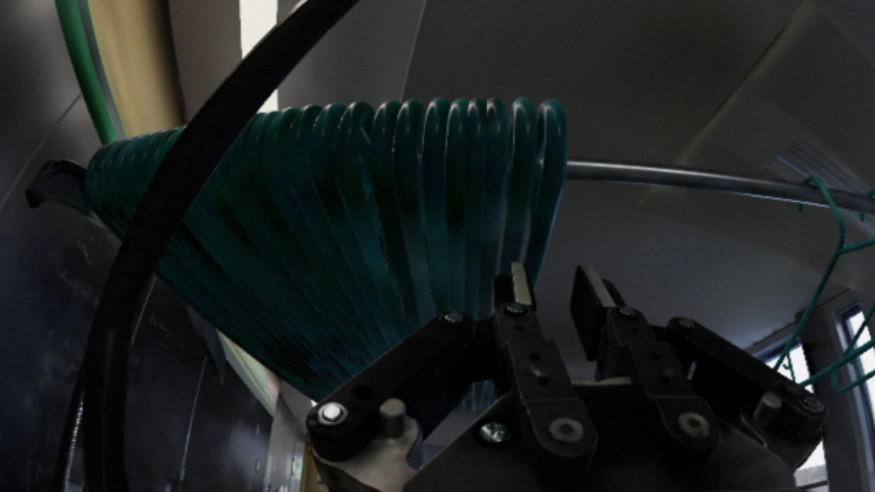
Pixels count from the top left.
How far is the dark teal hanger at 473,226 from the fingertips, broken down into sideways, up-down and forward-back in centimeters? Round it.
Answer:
3 to the left, 2 up, 1 forward
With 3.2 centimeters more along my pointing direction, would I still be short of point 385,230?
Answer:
no
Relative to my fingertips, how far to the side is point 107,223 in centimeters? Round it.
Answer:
23 to the left
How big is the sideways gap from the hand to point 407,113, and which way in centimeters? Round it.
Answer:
5 to the left
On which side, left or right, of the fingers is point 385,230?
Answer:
left
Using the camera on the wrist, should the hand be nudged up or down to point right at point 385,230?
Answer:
up
